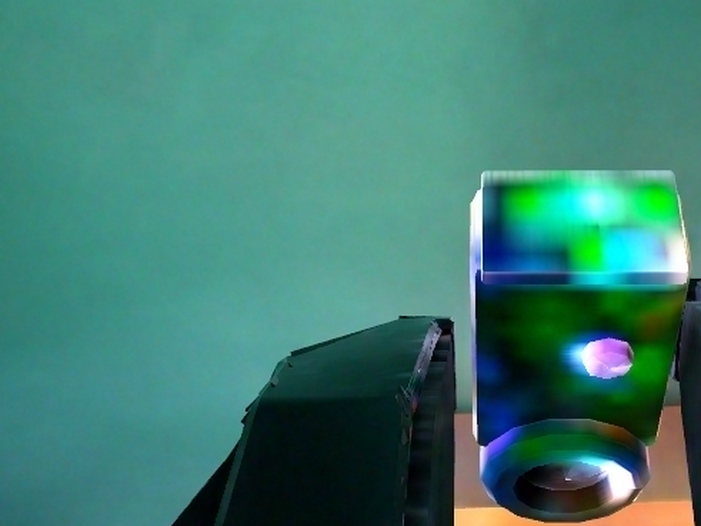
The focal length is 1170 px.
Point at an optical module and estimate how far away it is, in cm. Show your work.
Position in the image: (576, 298)
Opposite edges: (471, 346), (676, 346)
Apparent size = 676 - 471 = 205 px
Real size ≈ 1.3 cm
Distance = focal length * real size / apparent size = 1170 * 1.3 / 205 = 7.4 cm
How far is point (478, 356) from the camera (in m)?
0.07
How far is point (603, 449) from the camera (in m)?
0.08
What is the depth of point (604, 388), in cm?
7.6
